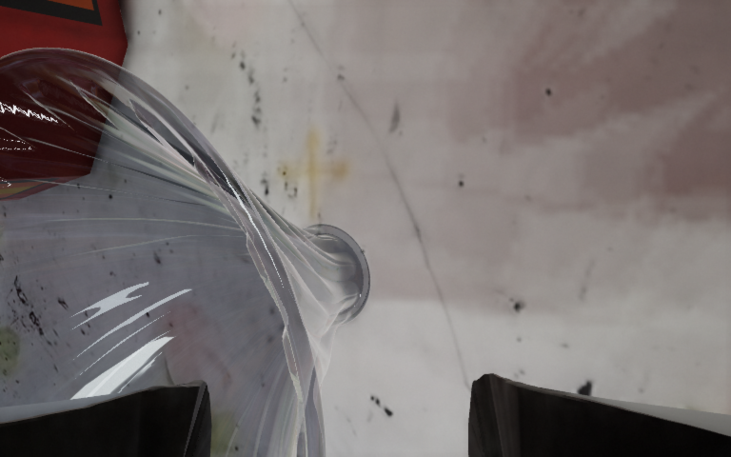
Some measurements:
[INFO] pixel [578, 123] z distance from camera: 13 cm
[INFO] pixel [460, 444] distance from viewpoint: 15 cm
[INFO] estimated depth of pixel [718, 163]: 11 cm
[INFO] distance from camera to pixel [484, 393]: 8 cm
